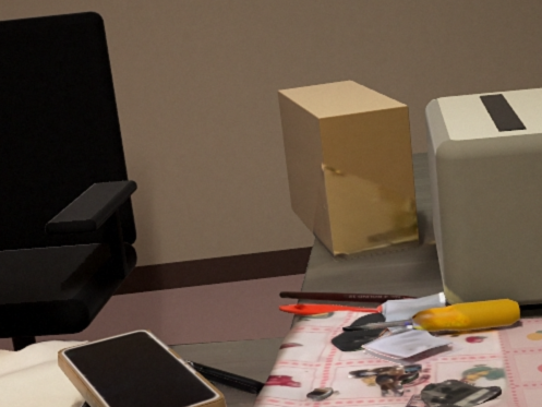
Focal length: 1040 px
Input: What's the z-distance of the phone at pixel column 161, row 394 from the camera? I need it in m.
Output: Around 0.762 meters.
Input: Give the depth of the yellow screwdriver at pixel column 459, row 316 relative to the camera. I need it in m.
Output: 0.924 meters or so.
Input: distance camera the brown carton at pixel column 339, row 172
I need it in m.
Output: Somewhere near 1.168 meters.
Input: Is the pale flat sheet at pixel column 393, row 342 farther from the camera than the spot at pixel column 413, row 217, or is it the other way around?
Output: That would be the spot at pixel column 413, row 217.
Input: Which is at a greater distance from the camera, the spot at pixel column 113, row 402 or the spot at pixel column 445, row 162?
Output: The spot at pixel column 445, row 162 is the farther one.
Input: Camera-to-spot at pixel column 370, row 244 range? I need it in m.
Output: It's about 1.192 meters away.
